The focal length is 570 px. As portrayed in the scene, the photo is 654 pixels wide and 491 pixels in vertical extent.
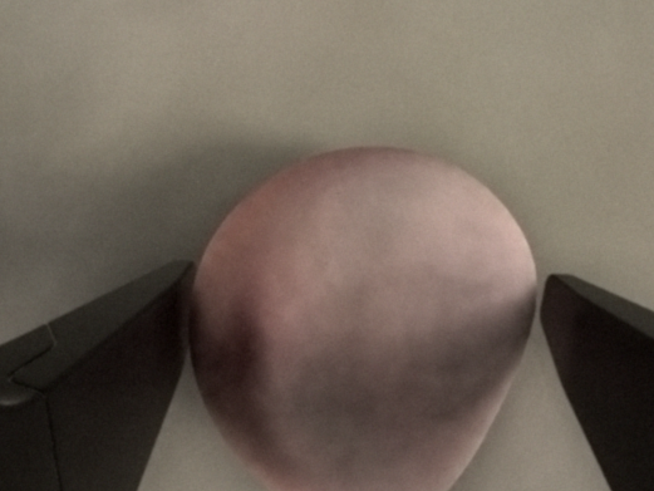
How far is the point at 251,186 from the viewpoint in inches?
5.59

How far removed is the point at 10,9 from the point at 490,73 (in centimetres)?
12.8

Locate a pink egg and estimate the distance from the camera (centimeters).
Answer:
(323, 379), 8.4 centimeters

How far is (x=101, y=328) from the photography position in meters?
0.077

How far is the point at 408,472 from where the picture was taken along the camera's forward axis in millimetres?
95

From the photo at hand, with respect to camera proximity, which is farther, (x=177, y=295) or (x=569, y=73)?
(x=569, y=73)

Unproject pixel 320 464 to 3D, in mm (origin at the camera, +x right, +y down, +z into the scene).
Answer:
(-1, 33, 90)

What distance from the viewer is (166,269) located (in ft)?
0.337

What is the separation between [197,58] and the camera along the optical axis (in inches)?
5.81

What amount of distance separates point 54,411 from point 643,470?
3.09 inches

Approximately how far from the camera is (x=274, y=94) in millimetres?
146

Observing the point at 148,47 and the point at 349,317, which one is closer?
the point at 349,317

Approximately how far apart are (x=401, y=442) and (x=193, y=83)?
0.102 meters

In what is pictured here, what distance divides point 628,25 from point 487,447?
0.378ft

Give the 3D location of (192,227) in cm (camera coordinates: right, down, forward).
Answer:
(-3.3, -0.4, 13.9)

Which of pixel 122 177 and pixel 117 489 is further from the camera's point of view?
pixel 122 177

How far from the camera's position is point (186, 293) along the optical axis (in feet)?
0.339

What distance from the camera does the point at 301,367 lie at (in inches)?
3.29
